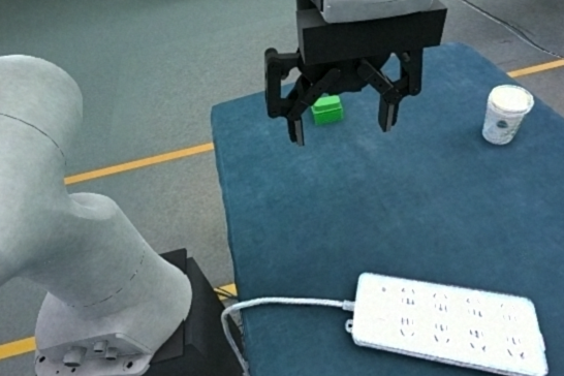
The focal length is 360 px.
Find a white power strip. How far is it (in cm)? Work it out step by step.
Position in the image: (440, 329)
Edge pixels: (440, 362), (456, 285)
Span in the image = √((456 - 440)² + (362 - 285)²) = 79 px
True span ≈ 10.2 cm
Depth = focal length × true span / span in the image = 360 × 10.2 / 79 = 46.5 cm
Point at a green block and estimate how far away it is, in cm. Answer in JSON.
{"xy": [329, 108], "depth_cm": 80.4}
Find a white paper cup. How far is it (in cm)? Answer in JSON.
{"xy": [498, 125], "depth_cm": 69.0}
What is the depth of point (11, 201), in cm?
26.7
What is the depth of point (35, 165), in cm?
29.7
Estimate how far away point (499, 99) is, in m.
0.680
